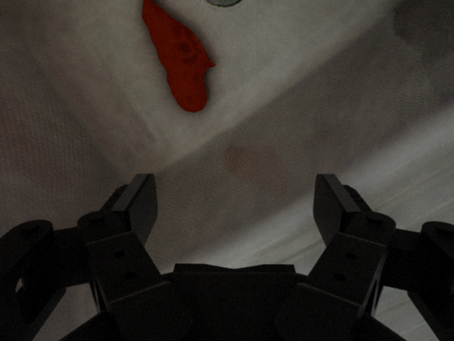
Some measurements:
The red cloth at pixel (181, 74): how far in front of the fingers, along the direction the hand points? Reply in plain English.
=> Something like 23.4 cm.
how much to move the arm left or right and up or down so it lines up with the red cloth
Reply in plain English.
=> Approximately 5.8 cm to the left and 2.7 cm up.
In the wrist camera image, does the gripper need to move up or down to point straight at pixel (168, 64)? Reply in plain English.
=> Go up to aim at pixel (168, 64).
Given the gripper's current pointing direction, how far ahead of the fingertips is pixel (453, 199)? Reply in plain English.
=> 4.5 cm.
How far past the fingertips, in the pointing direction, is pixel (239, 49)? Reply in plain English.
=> Close to 26.0 cm.
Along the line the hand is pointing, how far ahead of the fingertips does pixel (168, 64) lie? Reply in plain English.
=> 23.6 cm or so.
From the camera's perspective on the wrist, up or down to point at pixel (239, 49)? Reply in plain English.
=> Move up in the image.
